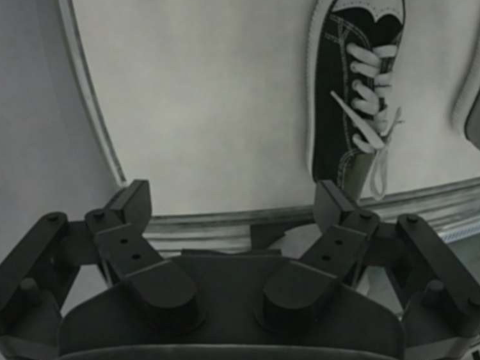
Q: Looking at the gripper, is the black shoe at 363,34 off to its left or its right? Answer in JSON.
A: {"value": "right"}
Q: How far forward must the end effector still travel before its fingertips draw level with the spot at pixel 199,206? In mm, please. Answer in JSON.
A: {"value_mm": 215}
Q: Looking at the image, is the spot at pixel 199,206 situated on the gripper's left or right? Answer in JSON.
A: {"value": "left"}
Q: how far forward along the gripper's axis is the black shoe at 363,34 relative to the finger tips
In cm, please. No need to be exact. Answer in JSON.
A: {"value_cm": 9}
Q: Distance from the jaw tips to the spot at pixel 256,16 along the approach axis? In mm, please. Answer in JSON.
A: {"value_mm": 137}
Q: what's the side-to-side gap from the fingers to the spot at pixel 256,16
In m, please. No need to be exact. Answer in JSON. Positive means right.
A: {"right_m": 0.02}
